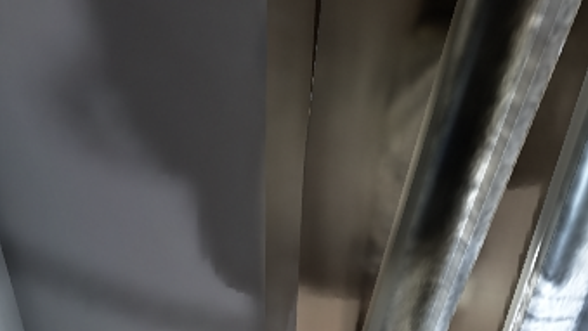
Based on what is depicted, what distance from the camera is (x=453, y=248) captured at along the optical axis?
14.4 centimetres

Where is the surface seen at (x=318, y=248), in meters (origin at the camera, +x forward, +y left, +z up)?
(0.173, -0.010, -0.027)

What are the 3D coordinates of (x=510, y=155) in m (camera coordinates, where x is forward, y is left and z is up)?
(0.121, -0.055, 0.003)

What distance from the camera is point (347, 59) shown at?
0.135 meters

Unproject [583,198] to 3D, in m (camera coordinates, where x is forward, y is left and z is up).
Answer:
(0.121, -0.075, -0.009)

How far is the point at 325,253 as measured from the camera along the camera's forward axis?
17.3 centimetres

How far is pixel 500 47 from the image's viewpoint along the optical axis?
10.9 centimetres

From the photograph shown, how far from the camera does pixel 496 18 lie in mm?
104

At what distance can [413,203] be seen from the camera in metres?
0.135

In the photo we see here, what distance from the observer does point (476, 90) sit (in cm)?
11.5

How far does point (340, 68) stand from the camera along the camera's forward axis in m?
0.137

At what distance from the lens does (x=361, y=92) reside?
139 millimetres
